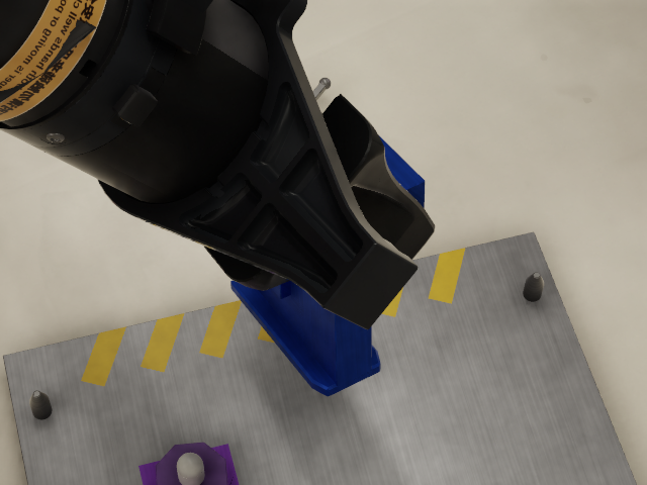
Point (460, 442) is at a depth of 22.3 inches.
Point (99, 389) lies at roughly 22.6 inches from the camera.
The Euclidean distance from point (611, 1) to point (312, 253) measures 13.7 inches.
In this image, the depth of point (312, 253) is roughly 15.1 inches.
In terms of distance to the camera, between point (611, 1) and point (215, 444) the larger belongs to point (611, 1).
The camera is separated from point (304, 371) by 20.9 inches.
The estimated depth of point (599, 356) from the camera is 23.6 inches.
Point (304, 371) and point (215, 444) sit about 2.1 inches from each other.
